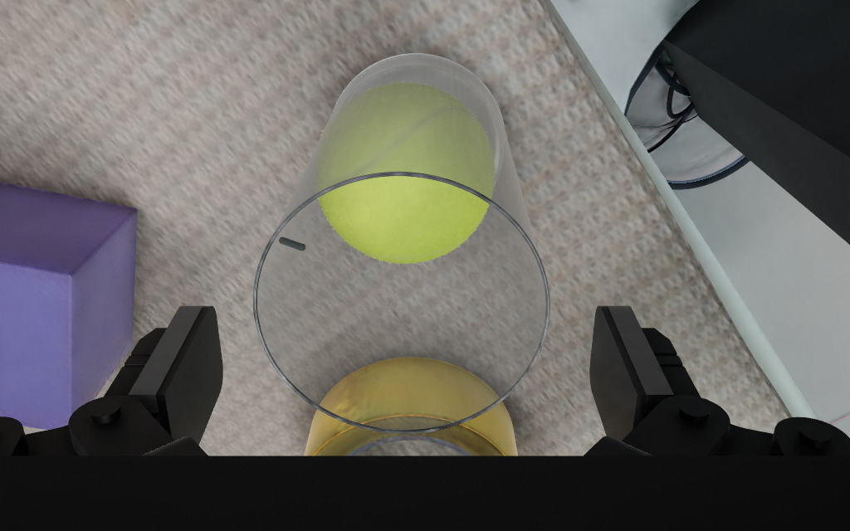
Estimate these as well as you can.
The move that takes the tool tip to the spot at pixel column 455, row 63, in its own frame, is 16 mm to the right, 30 mm up and 160 mm forward.
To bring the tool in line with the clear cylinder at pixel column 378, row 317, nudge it left.
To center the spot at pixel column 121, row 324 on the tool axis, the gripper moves 131 mm to the left and 83 mm down.
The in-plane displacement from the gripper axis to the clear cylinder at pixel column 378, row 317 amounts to 12 mm to the left and 39 mm down.
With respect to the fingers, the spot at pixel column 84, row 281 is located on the left.
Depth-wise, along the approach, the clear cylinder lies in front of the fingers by 75 mm.
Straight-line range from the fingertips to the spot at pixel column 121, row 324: 213 mm.
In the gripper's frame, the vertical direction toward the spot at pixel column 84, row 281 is down.
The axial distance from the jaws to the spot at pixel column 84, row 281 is 103 mm.
